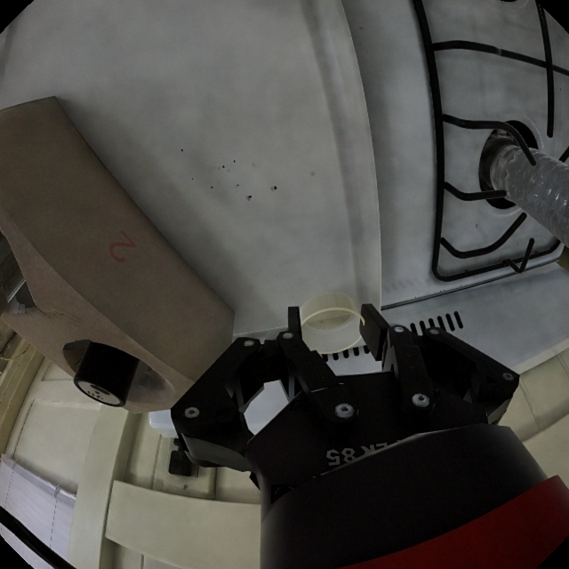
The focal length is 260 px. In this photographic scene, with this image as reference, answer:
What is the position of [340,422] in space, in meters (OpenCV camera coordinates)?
(0.016, 0.039, 0.065)

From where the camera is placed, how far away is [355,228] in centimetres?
16.4

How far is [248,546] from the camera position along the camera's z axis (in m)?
0.169

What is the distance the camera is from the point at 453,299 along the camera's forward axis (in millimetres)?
252

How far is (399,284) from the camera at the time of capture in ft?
0.821

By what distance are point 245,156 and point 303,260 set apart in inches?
3.14

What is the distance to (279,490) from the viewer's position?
0.167 ft

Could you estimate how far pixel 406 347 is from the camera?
0.101 metres

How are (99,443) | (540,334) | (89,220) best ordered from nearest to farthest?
(89,220), (540,334), (99,443)

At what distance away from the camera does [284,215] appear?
0.155 m

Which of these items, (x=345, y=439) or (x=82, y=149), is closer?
(x=345, y=439)

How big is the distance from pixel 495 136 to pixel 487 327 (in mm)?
205

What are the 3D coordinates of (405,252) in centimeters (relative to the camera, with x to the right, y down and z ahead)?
(11.3, -2.9, 22.5)

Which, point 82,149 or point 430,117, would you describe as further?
point 430,117

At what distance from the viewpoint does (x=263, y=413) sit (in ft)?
0.799

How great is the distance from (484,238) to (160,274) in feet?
1.076

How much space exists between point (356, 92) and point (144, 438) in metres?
0.478
